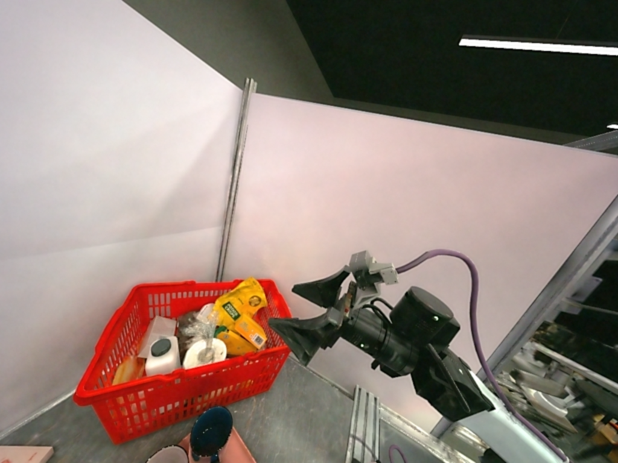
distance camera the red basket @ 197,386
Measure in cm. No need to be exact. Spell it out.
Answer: forty-four centimetres
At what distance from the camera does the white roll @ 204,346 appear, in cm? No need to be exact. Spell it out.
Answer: forty-nine centimetres
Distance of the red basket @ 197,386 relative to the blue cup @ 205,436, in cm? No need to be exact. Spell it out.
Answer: fifteen centimetres
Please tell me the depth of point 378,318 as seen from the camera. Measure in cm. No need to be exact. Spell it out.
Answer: twenty-seven centimetres
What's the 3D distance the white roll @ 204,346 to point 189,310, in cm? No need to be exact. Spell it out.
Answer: twenty-one centimetres
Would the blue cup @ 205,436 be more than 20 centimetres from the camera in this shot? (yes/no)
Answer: yes
